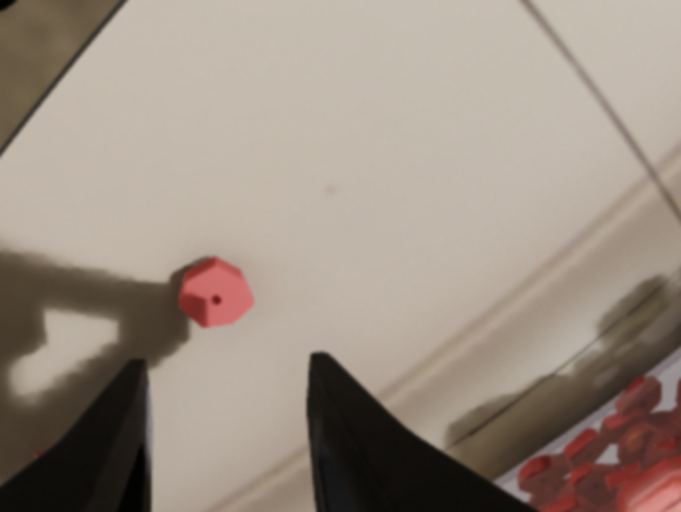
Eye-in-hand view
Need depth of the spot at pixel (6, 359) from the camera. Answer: 14.3 cm
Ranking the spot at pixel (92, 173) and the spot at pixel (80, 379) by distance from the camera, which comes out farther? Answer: the spot at pixel (80, 379)
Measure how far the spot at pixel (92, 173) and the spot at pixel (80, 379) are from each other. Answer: 5.3 cm
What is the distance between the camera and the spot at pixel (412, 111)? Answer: 12.8 cm
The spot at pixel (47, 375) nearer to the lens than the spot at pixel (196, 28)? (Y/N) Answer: N
